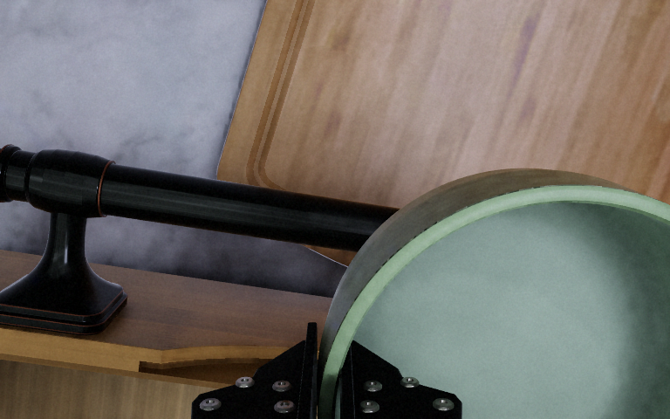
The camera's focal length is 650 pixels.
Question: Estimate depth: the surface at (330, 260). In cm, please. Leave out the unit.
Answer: 36.7

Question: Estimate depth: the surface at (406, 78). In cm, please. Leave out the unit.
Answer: 33.8

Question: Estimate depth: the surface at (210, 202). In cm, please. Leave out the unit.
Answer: 26.0

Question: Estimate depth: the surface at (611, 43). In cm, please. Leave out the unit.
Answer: 33.9

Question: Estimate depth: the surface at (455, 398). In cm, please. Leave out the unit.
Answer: 14.6

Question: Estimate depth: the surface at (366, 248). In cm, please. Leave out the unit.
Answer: 17.1

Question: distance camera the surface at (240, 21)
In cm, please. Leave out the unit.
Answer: 34.3

